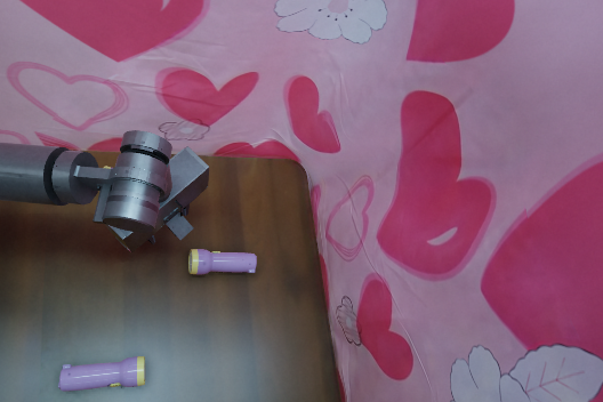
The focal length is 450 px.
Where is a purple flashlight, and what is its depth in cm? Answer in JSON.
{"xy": [230, 264], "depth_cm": 80.9}
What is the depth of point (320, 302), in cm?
88.1
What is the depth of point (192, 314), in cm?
79.2
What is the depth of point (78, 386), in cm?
67.1
